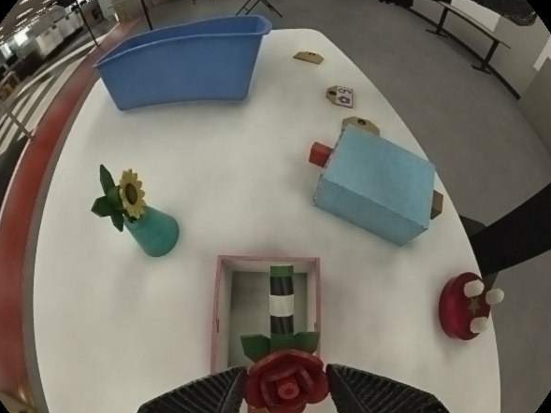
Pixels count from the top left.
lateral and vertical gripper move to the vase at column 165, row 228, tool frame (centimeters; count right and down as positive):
(-10.8, -6.2)
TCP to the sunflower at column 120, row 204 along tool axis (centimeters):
5.0
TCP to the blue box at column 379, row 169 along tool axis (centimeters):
9.7
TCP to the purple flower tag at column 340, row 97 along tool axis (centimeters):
21.8
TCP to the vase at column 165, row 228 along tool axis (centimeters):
10.8
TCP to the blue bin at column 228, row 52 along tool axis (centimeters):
14.7
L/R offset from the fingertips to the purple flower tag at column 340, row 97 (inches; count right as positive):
+3.8
